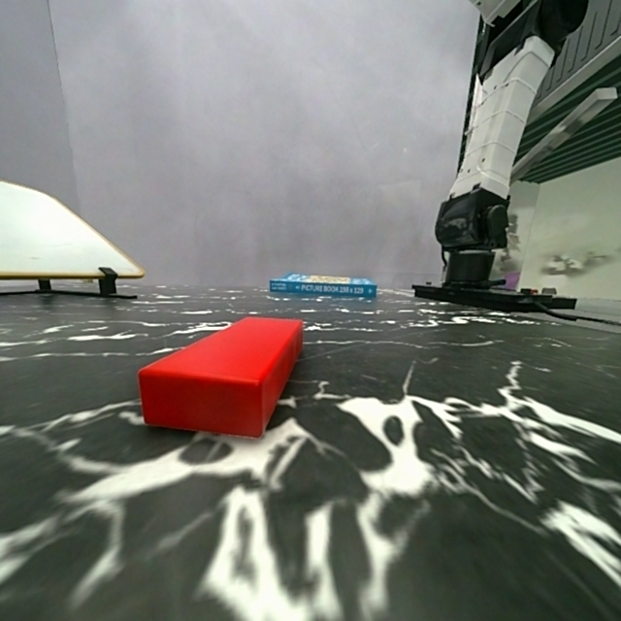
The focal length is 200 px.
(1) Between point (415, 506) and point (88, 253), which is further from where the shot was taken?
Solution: point (88, 253)
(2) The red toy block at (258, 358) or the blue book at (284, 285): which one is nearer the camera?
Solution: red toy block
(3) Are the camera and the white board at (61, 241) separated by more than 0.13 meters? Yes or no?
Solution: yes
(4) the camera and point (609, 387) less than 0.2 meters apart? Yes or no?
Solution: yes
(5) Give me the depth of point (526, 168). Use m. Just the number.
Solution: 0.515
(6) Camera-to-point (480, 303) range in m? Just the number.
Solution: 0.297
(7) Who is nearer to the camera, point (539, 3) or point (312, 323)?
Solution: point (312, 323)
